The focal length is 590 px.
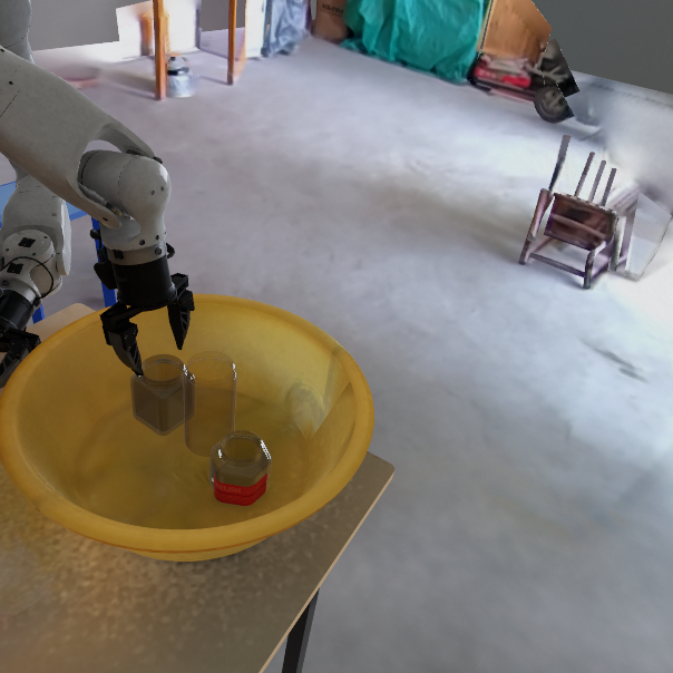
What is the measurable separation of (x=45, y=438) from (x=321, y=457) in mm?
370

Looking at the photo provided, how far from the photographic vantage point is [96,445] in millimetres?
868

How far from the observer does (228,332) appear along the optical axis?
98.2 cm

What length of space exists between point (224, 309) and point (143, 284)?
21.3 cm

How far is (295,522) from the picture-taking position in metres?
0.65

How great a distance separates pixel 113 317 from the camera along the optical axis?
2.493 ft

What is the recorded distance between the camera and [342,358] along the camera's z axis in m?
0.89

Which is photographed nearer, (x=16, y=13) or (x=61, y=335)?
(x=61, y=335)

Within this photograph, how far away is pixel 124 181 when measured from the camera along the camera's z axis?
2.260 ft

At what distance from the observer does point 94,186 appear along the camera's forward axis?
710mm

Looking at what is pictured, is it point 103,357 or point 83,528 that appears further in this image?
point 103,357

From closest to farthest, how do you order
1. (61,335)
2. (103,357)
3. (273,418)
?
(61,335)
(103,357)
(273,418)

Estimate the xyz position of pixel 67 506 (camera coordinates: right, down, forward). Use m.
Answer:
(-0.283, 0.179, 0.622)

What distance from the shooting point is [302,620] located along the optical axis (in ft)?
3.40

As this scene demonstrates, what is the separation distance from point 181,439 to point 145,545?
0.31 meters

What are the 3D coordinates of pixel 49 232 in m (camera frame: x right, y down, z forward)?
(-0.499, -0.181, 1.027)

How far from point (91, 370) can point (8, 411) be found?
0.18 meters
